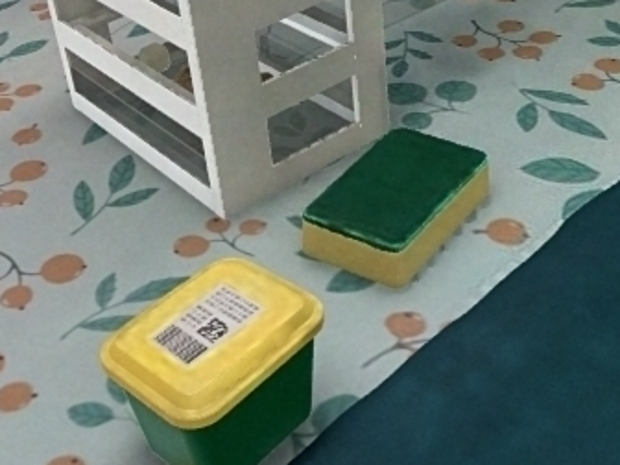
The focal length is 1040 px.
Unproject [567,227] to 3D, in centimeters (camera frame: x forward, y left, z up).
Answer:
(63.3, -15.3, 0.4)

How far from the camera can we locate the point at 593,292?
587 mm

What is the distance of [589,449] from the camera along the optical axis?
0.504 m

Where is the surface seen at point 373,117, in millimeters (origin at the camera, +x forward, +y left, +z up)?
(714, -44, 80)

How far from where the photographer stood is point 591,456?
0.501 metres

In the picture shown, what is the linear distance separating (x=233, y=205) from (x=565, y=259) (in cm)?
20.6

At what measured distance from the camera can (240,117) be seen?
0.636 metres

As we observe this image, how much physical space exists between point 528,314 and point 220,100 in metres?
0.215

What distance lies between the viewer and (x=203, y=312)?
48.8 centimetres

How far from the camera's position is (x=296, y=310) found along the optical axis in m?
0.484

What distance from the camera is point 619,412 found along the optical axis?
1.705ft

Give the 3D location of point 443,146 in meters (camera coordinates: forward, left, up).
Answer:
(0.657, -0.084, 0.055)

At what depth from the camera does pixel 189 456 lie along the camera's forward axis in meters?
0.477

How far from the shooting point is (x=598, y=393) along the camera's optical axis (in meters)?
0.530
